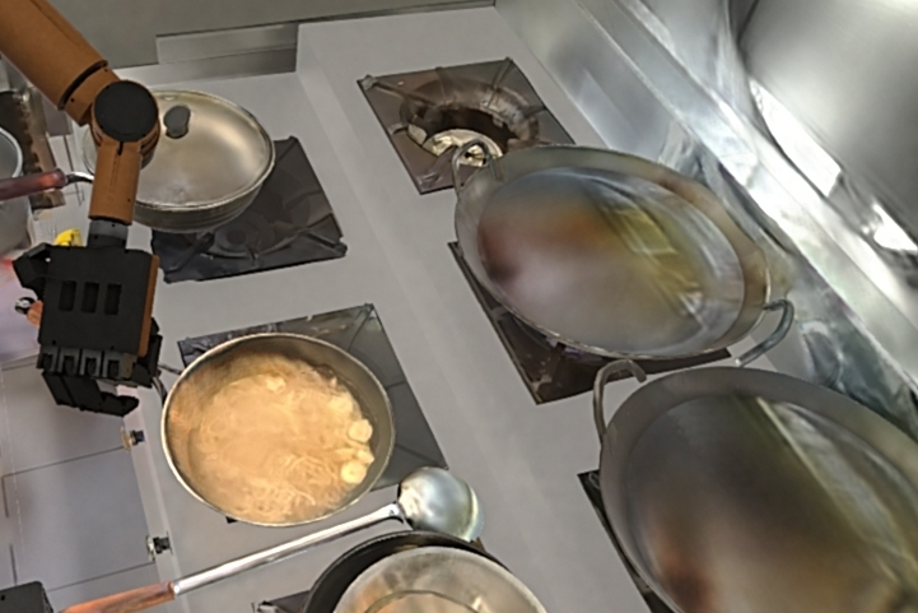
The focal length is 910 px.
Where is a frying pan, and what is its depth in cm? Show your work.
Location: (280, 419)
Edge pixels: (165, 452), (390, 407)
Size in the image = √((390 − 165)² + (452 − 407)²) = 229 px
Actual size ≈ 28.3 cm
Distance from the camera = focal length × actual size ÷ size in the image = 910 × 28.3 ÷ 229 = 112.5 cm
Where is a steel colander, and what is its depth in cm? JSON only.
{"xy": [479, 572], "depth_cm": 99.0}
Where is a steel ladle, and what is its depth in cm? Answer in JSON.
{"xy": [437, 490], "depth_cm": 113.3}
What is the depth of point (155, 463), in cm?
119.1
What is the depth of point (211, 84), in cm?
170.2
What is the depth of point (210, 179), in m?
1.354
